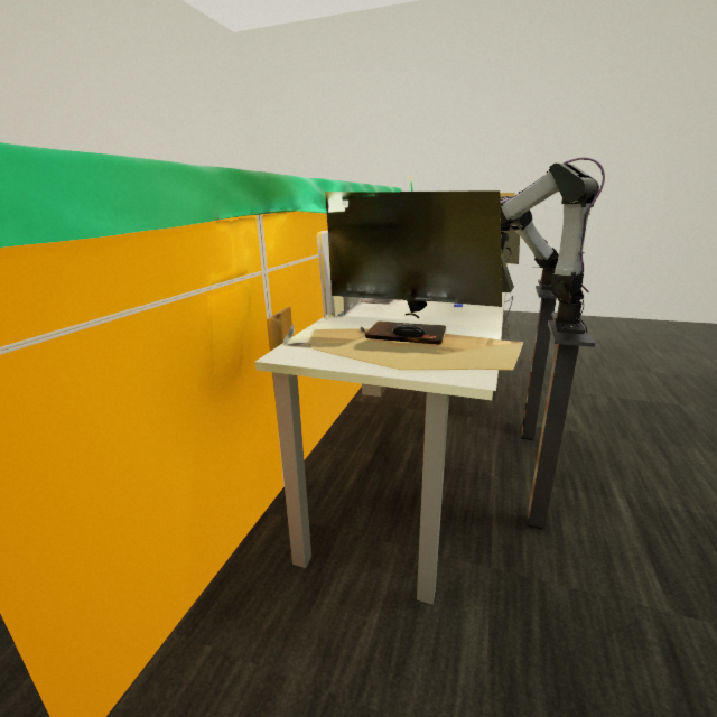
The real-world distance between the surface at (459,297) and the black monitor at (421,242) is approximately 0.2 meters.
The real-world distance between the brown cardboard sheet at (353,344) and the surface at (509,214) is approximately 0.6 meters.
The real-world distance between the surface at (343,236) and the surface at (283,388) is approximately 0.5 meters.
The real-world distance between the surface at (534,244) and the surface at (328,309) is approximately 0.9 meters.
